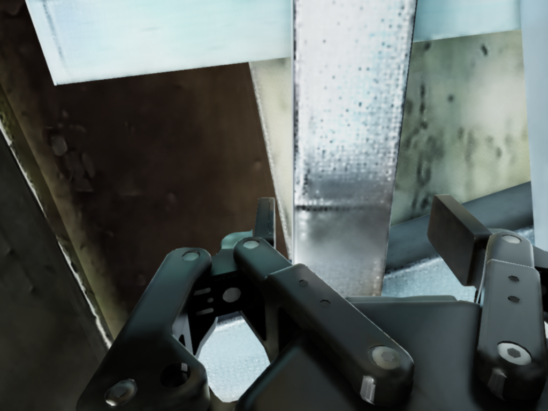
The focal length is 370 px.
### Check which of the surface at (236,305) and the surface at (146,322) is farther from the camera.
surface at (236,305)

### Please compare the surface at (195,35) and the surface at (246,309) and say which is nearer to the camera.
surface at (246,309)

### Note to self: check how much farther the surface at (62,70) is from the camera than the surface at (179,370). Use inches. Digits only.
4

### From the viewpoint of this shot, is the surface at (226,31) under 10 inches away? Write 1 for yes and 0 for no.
1

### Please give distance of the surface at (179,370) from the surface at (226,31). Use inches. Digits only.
6

